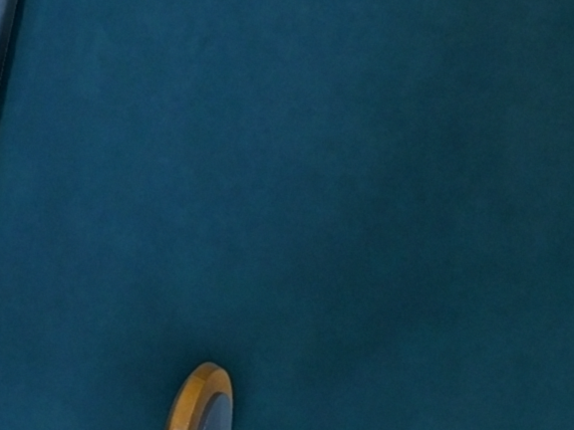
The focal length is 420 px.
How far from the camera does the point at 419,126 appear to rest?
110mm

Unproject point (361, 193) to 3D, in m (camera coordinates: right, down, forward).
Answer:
(0.018, -0.006, 0.110)

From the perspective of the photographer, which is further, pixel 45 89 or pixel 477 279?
pixel 477 279

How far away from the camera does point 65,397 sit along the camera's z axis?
10.6 cm

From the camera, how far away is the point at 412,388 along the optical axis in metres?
0.121

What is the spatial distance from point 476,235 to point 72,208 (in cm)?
10.2

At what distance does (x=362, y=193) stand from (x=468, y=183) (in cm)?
2.7

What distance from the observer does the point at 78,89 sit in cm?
9.5

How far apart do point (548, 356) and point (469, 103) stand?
6.9 centimetres

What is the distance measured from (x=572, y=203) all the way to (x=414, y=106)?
0.048 metres

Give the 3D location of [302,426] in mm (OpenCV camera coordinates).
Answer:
(3, 55, 118)

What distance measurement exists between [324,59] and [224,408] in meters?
0.085

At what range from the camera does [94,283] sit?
0.103m

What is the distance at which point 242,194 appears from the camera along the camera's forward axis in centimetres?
10.6

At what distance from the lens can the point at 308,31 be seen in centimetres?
10.2

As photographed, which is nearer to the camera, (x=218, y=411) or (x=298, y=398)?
(x=218, y=411)

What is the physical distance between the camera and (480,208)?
0.116 m

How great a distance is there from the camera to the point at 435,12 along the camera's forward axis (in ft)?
0.349

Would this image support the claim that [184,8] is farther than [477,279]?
No

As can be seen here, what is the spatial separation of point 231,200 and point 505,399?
0.089 metres

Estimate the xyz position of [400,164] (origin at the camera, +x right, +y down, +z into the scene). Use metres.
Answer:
(0.027, -0.013, 0.111)
